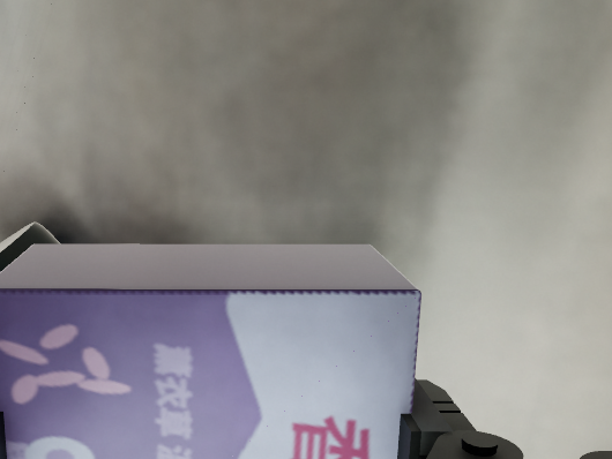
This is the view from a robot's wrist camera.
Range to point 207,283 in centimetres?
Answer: 11.9 cm
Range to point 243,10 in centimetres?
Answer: 15.8 cm
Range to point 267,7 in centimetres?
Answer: 15.7 cm
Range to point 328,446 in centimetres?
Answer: 12.2 cm
